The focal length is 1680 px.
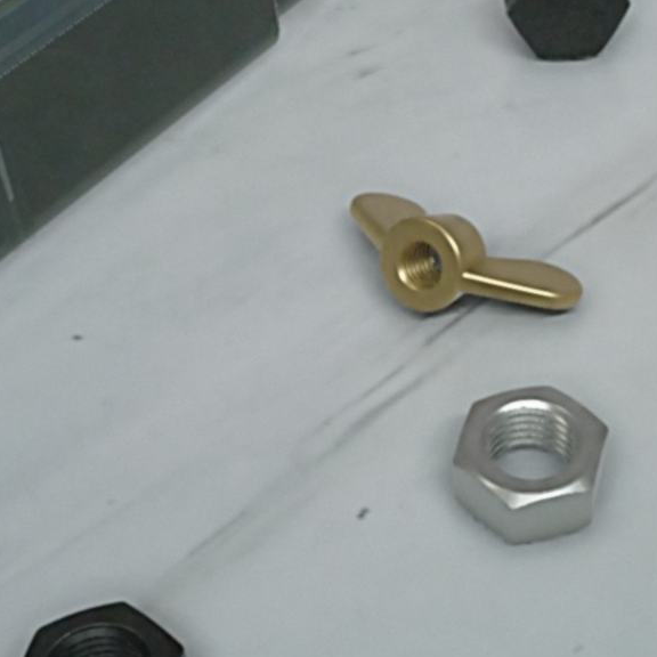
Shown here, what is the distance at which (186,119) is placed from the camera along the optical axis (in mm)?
357

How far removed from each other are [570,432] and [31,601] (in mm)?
92

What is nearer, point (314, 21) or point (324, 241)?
point (324, 241)

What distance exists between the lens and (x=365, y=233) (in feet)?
1.037

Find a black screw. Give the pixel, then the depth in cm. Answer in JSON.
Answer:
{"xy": [562, 18], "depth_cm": 35.2}

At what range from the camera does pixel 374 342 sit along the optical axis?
1.014 ft

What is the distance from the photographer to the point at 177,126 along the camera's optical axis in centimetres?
35.6

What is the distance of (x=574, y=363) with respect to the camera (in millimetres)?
301

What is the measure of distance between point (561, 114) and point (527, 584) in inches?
4.62

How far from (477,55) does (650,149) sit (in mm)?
48

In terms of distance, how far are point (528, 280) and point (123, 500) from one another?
0.268 ft

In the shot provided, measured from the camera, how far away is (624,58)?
35.9 centimetres

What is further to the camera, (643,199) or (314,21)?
(314,21)

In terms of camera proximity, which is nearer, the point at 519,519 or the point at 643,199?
the point at 519,519

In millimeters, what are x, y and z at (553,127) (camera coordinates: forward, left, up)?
(346, -47, 42)

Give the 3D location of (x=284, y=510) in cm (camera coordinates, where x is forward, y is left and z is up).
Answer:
(28.5, 0.7, -3.1)

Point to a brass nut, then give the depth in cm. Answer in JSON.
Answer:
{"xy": [398, 241], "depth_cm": 30.5}

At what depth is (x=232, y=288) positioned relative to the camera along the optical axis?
1.056 feet

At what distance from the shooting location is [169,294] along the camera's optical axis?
322 mm
